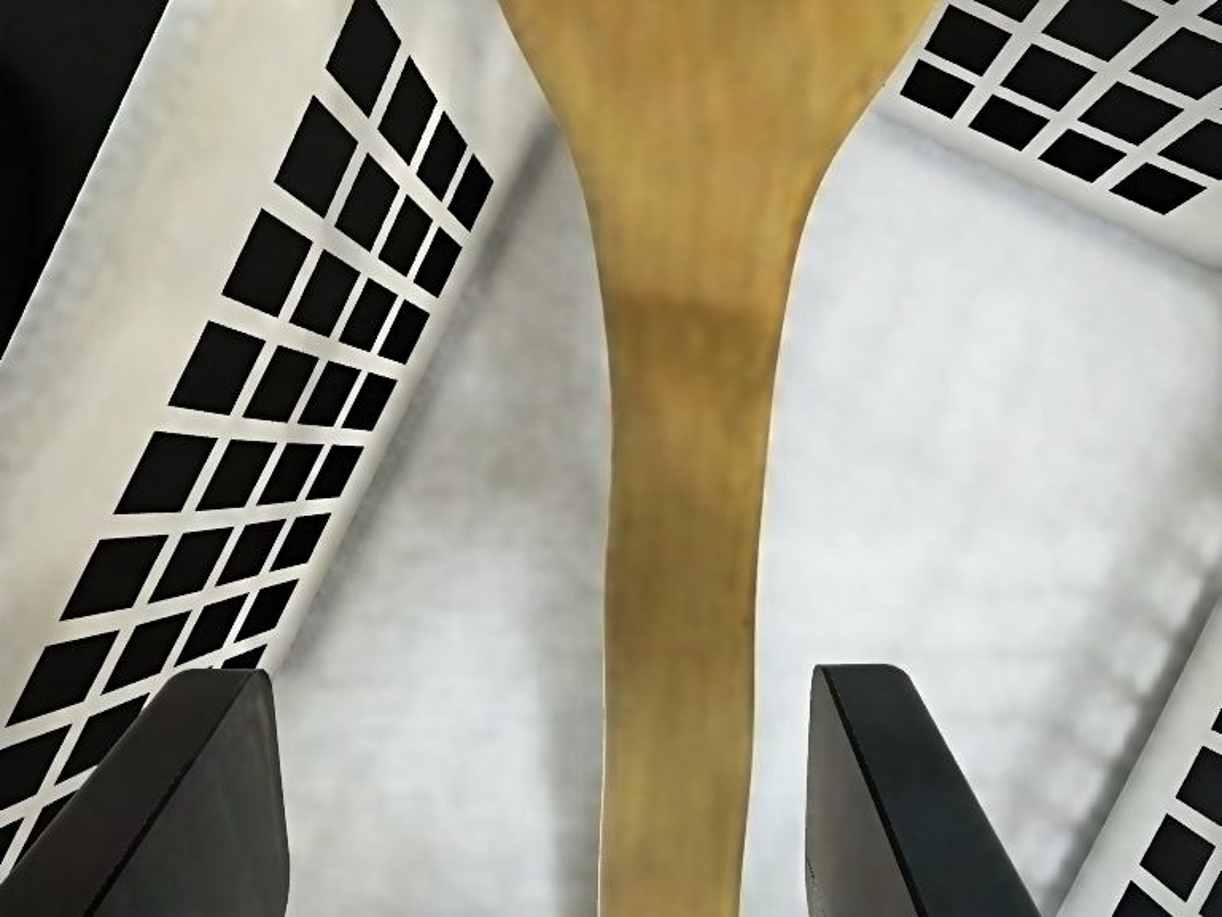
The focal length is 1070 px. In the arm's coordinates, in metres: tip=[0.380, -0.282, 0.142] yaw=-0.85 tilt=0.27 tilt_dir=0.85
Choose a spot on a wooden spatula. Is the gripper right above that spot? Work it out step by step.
Wooden spatula: pixel (683, 134)
Going straight down, the gripper lands at: (610, 568)
Gap right in the picture ≈ 0.012 m
Gap up in the picture ≈ 0.060 m
Picture right, in the arm's axes = (cos(yaw), sin(yaw)) = (cos(-0.85), sin(-0.85)) = (0.660, -0.751)
Picture up, in the arm's axes = (-sin(yaw), cos(yaw)) = (0.751, 0.660)
Move = gap right · picture right + gap up · picture up = 0.012 · (0.660, -0.751) + 0.060 · (0.751, 0.660) = (0.053, 0.031) m
Goal = tip + move = (0.380, -0.282) + (0.053, 0.031) = (0.433, -0.251) m
Length of the move = √(0.053² + 0.031²) = 0.061 m
Lined up (within 0.02 m)? 0.061 ≥ 0.02, so no
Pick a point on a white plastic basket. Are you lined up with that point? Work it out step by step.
White plastic basket: pixel (502, 589)
Going straight down, the gripper lands at: (610, 568)
Gap right in the picture ≈ -0.021 m
Gap up in the picture ≈ -0.004 m
Picture right, in the arm's axes = (cos(yaw), sin(yaw)) = (cos(-0.85), sin(-0.85)) = (0.660, -0.751)
Picture up, in the arm's axes = (-sin(yaw), cos(yaw)) = (0.751, 0.660)
Move = gap right · picture right + gap up · picture up = -0.021 · (0.660, -0.751) + (-0.004) · (0.751, 0.660) = (-0.017, 0.013) m
Goal = tip + move = (0.380, -0.282) + (-0.017, 0.013) = (0.363, -0.269) m
Length of the move = √((-0.017)² + 0.013²) = 0.021 m
Lined up (within 0.02 m)? 0.021 ≥ 0.02, so no
